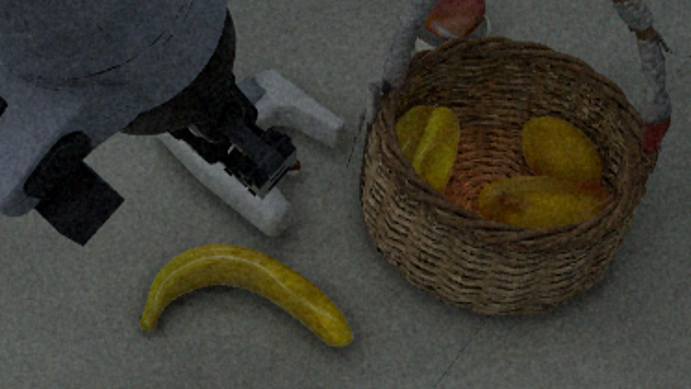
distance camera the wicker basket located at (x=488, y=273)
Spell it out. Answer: eight hundred thirty-seven millimetres
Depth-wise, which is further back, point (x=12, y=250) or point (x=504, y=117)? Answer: point (x=504, y=117)
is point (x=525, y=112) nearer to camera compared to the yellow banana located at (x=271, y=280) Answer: nope
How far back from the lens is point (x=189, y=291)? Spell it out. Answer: eight hundred fifty-eight millimetres
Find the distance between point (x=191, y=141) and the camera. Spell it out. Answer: five hundred twenty-two millimetres
